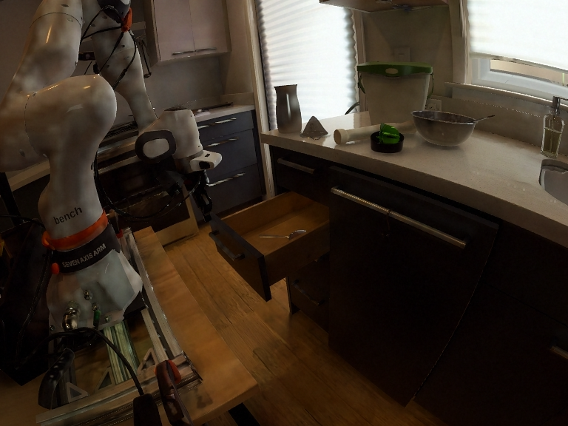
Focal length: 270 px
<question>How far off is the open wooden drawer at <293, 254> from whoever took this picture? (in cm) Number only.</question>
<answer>73.0</answer>
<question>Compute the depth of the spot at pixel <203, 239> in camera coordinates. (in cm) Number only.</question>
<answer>204.7</answer>
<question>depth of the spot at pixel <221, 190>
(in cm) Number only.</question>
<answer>214.1</answer>
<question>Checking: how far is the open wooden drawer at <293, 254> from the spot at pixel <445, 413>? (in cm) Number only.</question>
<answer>77.3</answer>
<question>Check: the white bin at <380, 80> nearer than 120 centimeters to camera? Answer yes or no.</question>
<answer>yes</answer>
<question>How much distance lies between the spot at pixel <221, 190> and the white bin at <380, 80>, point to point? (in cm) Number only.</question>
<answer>161.5</answer>
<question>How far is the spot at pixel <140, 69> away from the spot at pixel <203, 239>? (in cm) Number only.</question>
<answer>163.7</answer>
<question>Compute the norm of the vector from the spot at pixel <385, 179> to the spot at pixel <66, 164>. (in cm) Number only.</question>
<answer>82.1</answer>
